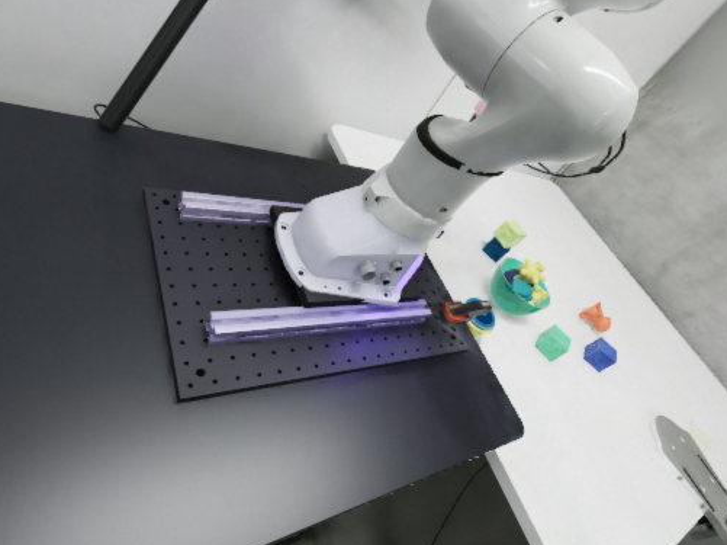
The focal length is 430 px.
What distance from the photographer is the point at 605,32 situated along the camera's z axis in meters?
1.331

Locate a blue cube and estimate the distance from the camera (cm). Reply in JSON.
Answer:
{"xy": [595, 356], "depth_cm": 109.2}

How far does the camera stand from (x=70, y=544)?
33.6 cm

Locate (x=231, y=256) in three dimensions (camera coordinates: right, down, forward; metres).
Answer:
(-0.179, -0.022, 0.578)

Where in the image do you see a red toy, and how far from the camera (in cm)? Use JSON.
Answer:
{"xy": [592, 317], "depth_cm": 122.0}

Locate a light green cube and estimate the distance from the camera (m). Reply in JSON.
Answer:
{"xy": [507, 231], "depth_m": 1.141}

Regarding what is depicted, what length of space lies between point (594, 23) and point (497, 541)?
5.334 ft

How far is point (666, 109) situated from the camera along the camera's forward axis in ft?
5.271

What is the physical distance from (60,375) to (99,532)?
14.5 centimetres

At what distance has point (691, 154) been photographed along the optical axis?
154.4 centimetres

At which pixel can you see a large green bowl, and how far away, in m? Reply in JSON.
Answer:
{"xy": [497, 292], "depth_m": 1.019}

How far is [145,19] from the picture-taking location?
851 millimetres

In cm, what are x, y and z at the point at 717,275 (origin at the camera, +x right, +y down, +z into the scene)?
(122.4, 1.0, 148.1)

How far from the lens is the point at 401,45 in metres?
1.107

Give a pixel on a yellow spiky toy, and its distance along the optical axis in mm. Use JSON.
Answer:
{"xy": [524, 275], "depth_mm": 998}

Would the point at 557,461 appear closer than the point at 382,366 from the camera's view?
No

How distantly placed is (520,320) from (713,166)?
1.049 meters

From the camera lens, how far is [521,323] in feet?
3.504

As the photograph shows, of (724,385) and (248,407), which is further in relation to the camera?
(724,385)

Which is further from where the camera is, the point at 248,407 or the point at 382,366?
the point at 382,366

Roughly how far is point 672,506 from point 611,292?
737 millimetres

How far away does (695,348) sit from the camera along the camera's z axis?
5.011 ft
